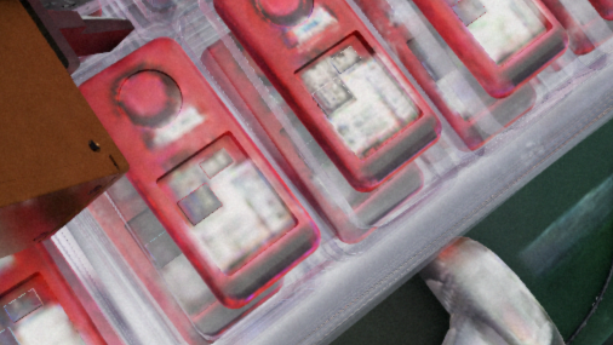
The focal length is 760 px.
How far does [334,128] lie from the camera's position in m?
0.327

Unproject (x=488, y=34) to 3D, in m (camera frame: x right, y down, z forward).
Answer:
(0.086, -0.065, 0.361)

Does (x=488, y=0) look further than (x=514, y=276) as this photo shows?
No

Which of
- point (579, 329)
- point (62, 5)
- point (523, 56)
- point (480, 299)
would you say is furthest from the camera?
point (579, 329)

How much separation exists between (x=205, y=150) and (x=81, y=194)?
0.334 feet

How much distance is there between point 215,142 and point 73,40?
0.236 ft

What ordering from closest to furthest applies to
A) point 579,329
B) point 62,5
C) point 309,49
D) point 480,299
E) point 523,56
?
point 62,5
point 309,49
point 523,56
point 480,299
point 579,329

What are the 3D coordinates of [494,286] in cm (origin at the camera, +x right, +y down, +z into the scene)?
(9.6, 5.8, 39.1)

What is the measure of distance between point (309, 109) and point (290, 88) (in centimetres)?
1.2

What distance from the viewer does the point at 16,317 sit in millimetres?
296

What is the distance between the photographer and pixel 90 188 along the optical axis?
8.59 inches

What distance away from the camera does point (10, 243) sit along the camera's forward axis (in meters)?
0.218

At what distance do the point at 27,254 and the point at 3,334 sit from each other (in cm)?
3.2

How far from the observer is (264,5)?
1.099 ft

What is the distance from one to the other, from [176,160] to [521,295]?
194mm

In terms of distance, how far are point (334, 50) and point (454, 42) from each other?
0.193 feet

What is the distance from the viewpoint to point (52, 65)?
22.8 cm

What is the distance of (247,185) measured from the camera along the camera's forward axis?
317 mm

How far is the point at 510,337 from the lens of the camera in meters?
0.389

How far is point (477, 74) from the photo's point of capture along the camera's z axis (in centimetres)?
35.7

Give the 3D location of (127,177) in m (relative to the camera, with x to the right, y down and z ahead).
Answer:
(-0.073, 0.002, 0.308)

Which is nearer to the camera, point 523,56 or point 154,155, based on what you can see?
point 154,155

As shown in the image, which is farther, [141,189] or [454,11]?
[454,11]
